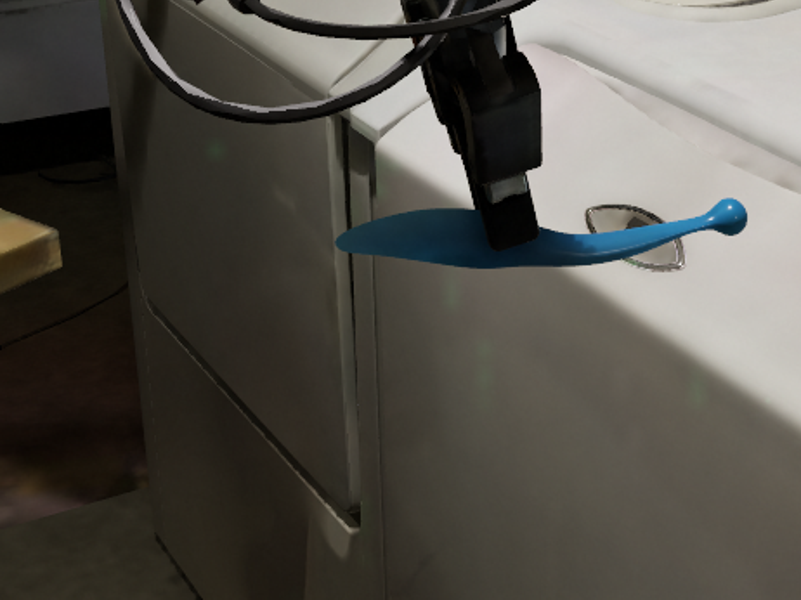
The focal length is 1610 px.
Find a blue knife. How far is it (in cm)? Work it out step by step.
Location: (387, 234)
Edges: (335, 243), (743, 229)
Apparent size = sqrt((743 - 335)**2 + (243 - 229)**2) = 408 px
Physical size ~ 17.6 cm
Depth = focal length * physical size / apparent size = 1610 * 17.6 / 408 = 69.5 cm
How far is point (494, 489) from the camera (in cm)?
114.7
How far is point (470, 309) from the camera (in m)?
1.119
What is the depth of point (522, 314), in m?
1.057
